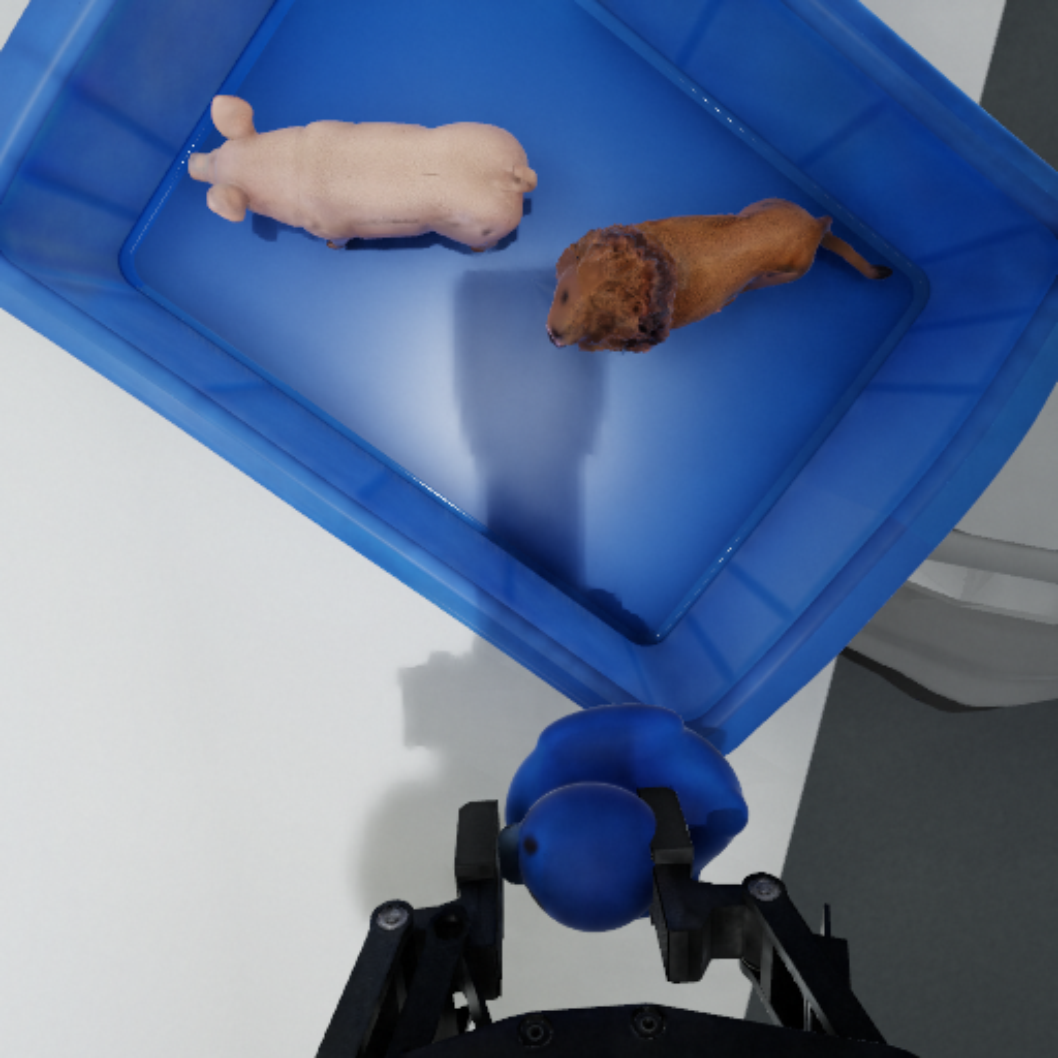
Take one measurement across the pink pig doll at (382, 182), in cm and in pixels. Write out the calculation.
Real span ≈ 9.5 cm
Edges: (188, 162), (522, 198)
Apparent span = √((522 - 188)² + (198 - 162)²) = 336 px
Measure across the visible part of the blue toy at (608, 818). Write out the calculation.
Real span ≈ 4.8 cm
Edges: (535, 902), (687, 729)
Apparent span = √((687 - 535)² + (902 - 729)²) = 230 px
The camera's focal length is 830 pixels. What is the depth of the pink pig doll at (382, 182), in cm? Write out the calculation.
Distance = focal length × real span / apparent span = 830 × 9.5 / 336 = 23.5 cm
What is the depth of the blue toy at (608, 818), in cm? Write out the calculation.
Distance = focal length × real span / apparent span = 830 × 4.8 / 230 = 17.3 cm
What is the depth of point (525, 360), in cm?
27.3
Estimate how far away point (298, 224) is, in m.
0.232
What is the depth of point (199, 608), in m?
0.287
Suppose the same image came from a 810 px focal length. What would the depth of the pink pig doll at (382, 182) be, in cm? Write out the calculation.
Distance = focal length × real span / apparent span = 810 × 9.5 / 336 = 22.9 cm
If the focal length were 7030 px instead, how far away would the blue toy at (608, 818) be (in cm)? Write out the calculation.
Distance = focal length × real span / apparent span = 7030 × 4.8 / 230 = 146.7 cm
